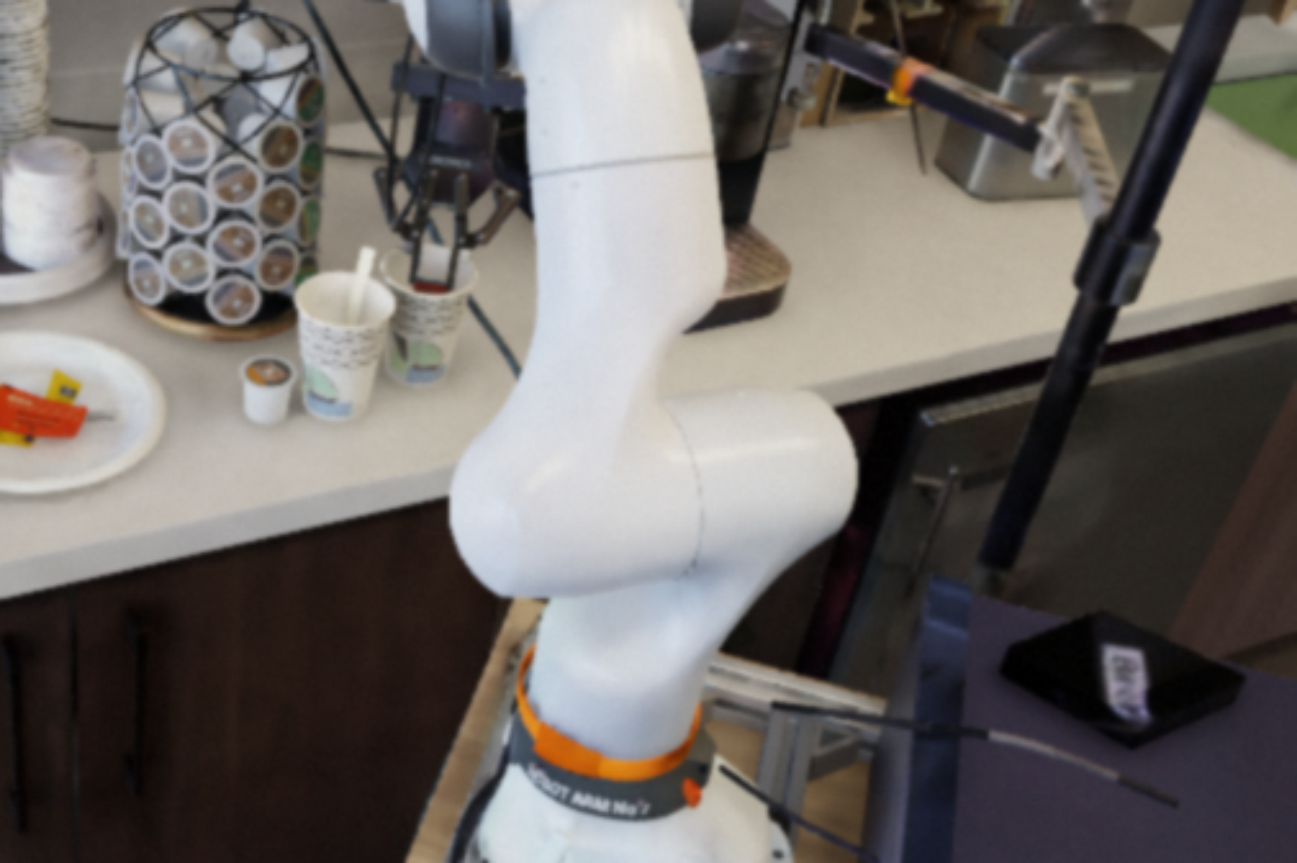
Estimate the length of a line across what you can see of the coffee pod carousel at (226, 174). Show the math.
True size ≈ 18.7 cm
Opposite edges: (121, 172), (323, 176)
Size in the image = sqrt((323 - 121)^2 + (176 - 172)^2) = 202 px
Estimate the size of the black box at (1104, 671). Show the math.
True size ≈ 12.4 cm
Opposite edges: (1032, 635), (1200, 719)
Size in the image = sqrt((1200 - 1032)^2 + (719 - 635)^2) = 188 px
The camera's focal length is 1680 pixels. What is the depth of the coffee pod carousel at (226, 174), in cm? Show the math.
Depth = focal length * true size / size in the image = 1680 * 18.7 / 202 = 155.5 cm
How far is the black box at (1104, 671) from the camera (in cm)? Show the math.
Depth = focal length * true size / size in the image = 1680 * 12.4 / 188 = 110.8 cm
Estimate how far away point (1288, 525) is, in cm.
238.8
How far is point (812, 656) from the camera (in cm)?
199.5
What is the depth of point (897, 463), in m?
1.803
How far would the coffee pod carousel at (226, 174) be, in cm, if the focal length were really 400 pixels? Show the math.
Depth = focal length * true size / size in the image = 400 * 18.7 / 202 = 37.0 cm
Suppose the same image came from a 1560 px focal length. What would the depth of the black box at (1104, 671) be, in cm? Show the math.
Depth = focal length * true size / size in the image = 1560 * 12.4 / 188 = 102.9 cm
